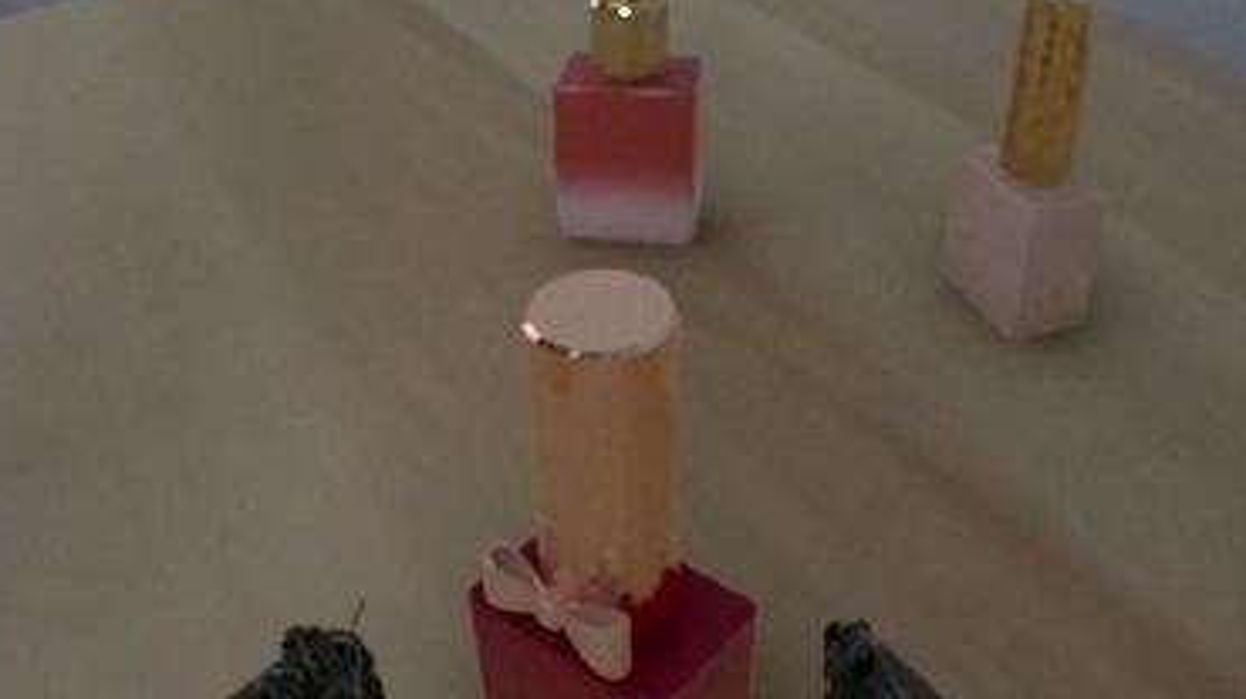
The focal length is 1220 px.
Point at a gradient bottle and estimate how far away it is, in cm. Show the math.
Pixel: (626, 180)
Endpoints: (553, 146), (701, 146)
Apparent size = 701 - 553 = 148 px
Actual size ≈ 3.3 cm
Depth = focal length * actual size / apparent size = 1220 * 3.3 / 148 = 27.2 cm
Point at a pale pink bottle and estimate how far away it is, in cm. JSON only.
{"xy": [1018, 265], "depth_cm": 24.1}
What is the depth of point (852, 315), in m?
0.259
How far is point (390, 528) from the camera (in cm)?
20.7
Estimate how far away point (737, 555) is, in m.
0.203
